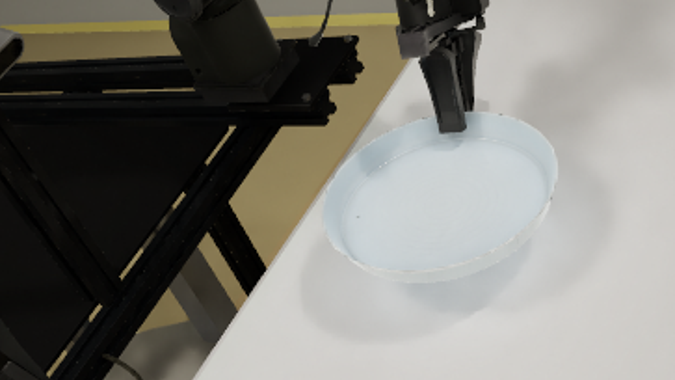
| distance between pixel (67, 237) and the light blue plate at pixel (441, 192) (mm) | 378 |
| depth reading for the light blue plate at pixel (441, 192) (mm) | 801 |
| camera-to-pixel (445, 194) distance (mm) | 798 |
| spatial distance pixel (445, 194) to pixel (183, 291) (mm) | 555 |
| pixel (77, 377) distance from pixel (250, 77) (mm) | 344 |
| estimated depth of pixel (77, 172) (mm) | 1239 |
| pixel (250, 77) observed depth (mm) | 1092 |
